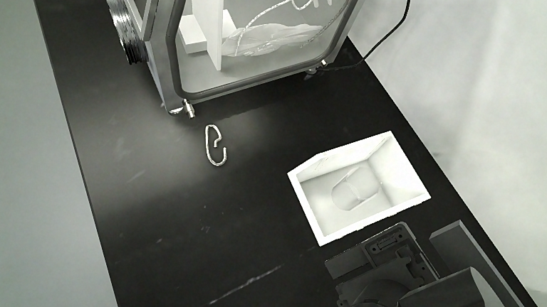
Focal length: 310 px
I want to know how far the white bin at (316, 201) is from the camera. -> 651 mm
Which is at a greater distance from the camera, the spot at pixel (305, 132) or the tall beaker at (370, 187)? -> The spot at pixel (305, 132)
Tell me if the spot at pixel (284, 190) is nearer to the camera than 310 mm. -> Nope
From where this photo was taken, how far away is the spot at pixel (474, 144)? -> 651 mm
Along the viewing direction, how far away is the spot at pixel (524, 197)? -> 594 mm
